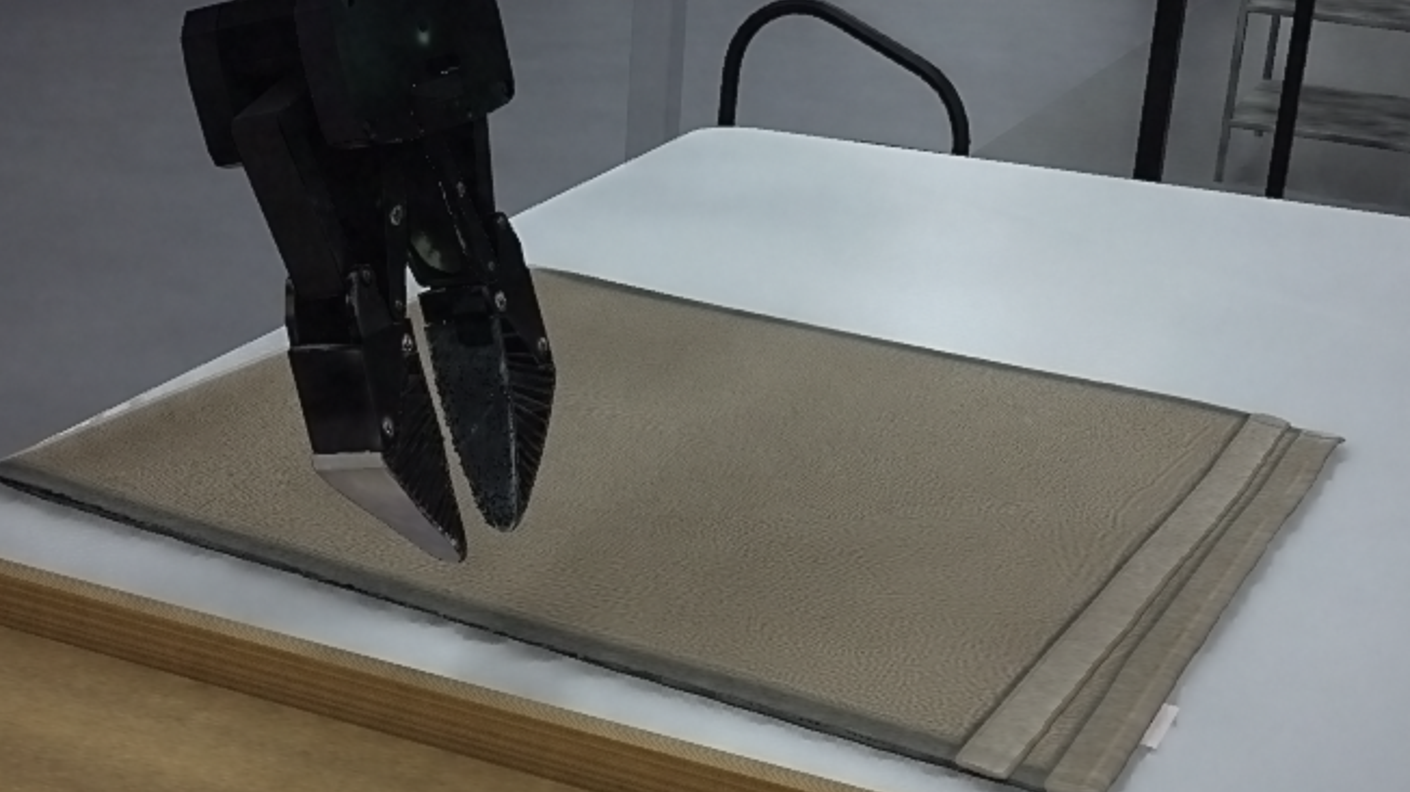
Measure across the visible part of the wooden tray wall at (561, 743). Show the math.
Physical span ≈ 1.9 cm
Edges: (552, 780), (571, 710)
Span in the image = √((571 - 552)² + (780 - 710)²) = 73 px
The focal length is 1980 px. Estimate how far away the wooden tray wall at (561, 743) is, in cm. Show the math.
Depth = focal length · physical span / span in the image = 1980 · 1.9 / 73 = 51.5 cm
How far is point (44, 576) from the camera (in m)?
0.573
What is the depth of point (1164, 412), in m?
0.820
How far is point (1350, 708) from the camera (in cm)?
59.5
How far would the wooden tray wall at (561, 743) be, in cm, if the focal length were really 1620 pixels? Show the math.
Depth = focal length · physical span / span in the image = 1620 · 1.9 / 73 = 42.2 cm
